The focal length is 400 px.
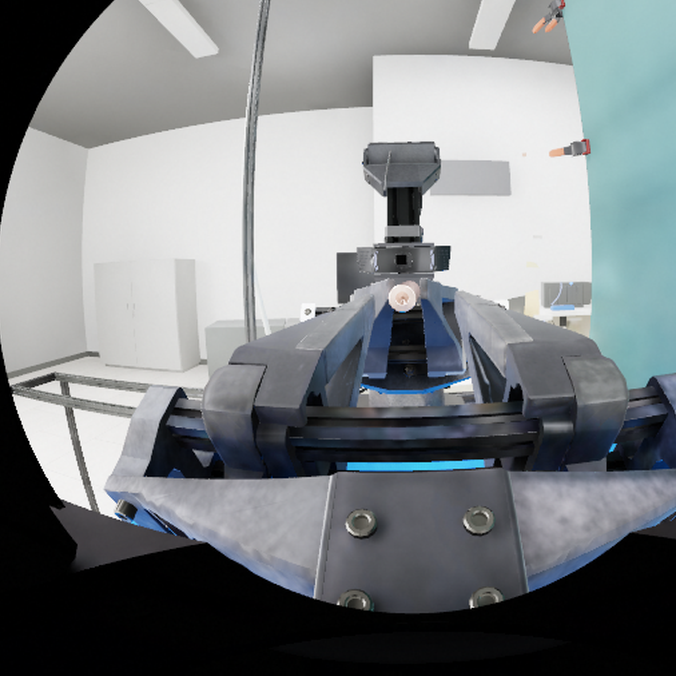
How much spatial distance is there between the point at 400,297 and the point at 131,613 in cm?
16.6

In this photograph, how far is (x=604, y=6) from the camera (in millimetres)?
428

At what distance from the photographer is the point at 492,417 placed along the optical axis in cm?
9.0

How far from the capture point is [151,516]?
8.7cm

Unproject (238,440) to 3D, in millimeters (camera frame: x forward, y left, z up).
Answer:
(90, 24, -24)

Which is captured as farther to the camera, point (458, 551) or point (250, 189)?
point (250, 189)

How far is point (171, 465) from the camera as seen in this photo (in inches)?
3.92

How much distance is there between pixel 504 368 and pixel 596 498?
4.7 cm

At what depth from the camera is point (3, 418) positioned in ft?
0.04

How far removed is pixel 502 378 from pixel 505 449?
5.2 cm

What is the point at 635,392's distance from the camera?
82 millimetres

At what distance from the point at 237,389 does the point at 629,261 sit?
708 millimetres

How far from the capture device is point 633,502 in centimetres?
5.4

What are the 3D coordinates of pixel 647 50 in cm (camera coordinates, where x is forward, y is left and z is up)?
(36.0, -46.9, 44.0)

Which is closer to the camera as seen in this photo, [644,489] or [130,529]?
[130,529]

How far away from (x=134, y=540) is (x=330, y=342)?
94mm

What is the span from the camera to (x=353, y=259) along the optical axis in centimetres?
195.8

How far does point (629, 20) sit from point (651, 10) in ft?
0.24

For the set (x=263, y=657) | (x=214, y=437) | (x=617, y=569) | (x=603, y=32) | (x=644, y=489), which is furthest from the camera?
(x=603, y=32)

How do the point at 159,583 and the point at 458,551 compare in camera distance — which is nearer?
the point at 159,583

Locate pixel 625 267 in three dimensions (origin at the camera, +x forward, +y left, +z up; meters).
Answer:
(0.563, -0.505, 0.112)

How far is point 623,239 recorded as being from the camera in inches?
22.12

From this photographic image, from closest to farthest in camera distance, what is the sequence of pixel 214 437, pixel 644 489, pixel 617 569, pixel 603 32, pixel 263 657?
pixel 617 569 → pixel 263 657 → pixel 644 489 → pixel 214 437 → pixel 603 32
